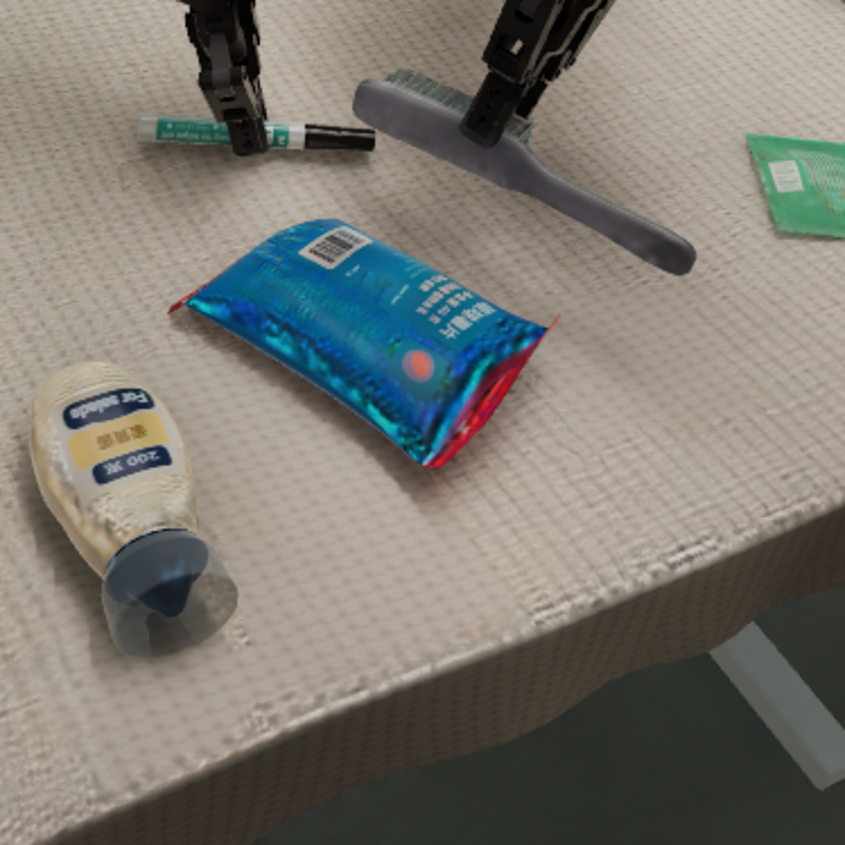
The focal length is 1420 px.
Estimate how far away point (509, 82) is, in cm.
75.3
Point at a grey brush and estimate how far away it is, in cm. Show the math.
Position in the image: (391, 111)
Edges: (363, 81), (686, 240)
Size in pixels = sqrt((686 - 363)**2 + (240 - 81)**2) = 360 px
Physical size ~ 19.8 cm
Depth = focal length * physical size / size in pixels = 1420 * 19.8 / 360 = 78.1 cm
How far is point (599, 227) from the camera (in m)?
0.759
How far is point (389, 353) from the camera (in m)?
0.732
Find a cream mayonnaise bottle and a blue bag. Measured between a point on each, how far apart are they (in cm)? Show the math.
Cream mayonnaise bottle: pixel (100, 450), depth ~ 66.6 cm
Blue bag: pixel (364, 355), depth ~ 73.1 cm
Difference in the image plane ~ 13.7 cm
Depth difference = 73.1 - 66.6 = 6.5 cm
Straight-line distance = sqrt(difference in the image plane**2 + depth difference**2) = sqrt(13.7**2 + 6.5**2) = 15.2 cm
